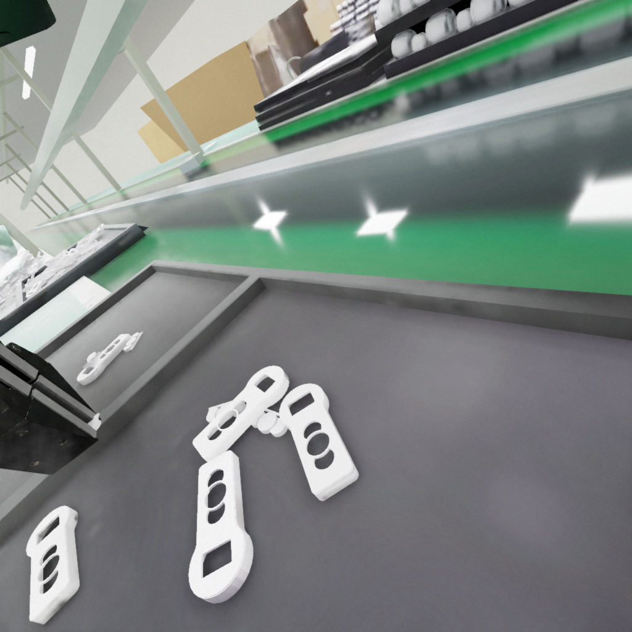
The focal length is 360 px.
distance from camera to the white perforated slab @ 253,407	18.1 cm
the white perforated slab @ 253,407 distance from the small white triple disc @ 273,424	1.4 cm
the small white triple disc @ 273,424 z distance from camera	17.5 cm
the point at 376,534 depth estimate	12.0 cm
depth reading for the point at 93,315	45.7 cm
